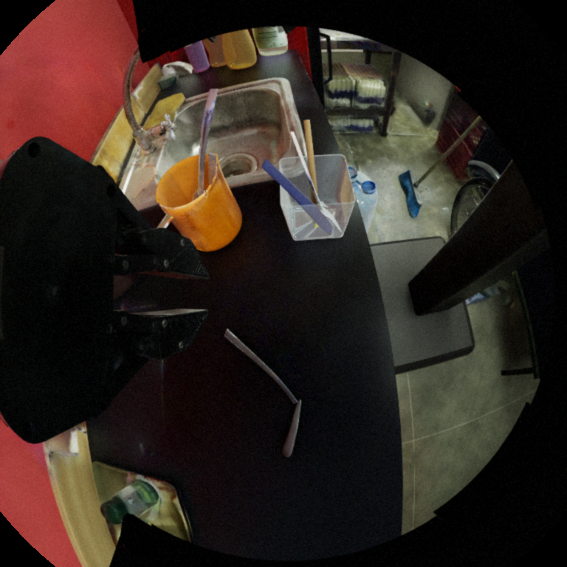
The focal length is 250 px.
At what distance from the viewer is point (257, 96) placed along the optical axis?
50.5cm

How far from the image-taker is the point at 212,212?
10.25 inches

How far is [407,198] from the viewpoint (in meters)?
1.320

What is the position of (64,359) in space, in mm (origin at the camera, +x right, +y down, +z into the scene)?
(-61, 21, 48)

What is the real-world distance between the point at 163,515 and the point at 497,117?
0.421 m

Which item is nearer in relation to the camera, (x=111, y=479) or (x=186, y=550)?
(x=186, y=550)

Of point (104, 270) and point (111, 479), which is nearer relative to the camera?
point (104, 270)

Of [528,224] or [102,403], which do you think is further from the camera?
[528,224]

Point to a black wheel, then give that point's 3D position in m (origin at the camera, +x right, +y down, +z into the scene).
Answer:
[469, 186], at (0.940, -0.492, 0.959)

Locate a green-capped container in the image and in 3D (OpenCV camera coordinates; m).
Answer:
(133,497), at (-0.178, 0.255, 0.181)

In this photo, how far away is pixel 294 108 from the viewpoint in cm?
41.5

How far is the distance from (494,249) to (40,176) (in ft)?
2.140

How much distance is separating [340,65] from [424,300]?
5.085ft

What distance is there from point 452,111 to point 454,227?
0.839m

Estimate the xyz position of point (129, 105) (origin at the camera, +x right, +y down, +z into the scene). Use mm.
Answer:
(-291, -337, 325)

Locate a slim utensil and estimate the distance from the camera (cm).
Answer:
(289, 449), 22.1 cm

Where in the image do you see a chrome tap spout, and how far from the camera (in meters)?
[136, 54], 0.234 meters

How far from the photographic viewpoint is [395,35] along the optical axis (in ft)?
0.029

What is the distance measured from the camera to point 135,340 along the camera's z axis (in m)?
0.110

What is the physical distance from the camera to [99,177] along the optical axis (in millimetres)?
60

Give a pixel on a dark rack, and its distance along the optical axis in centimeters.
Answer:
(361,46), 87.3 centimeters

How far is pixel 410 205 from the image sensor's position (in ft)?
4.247
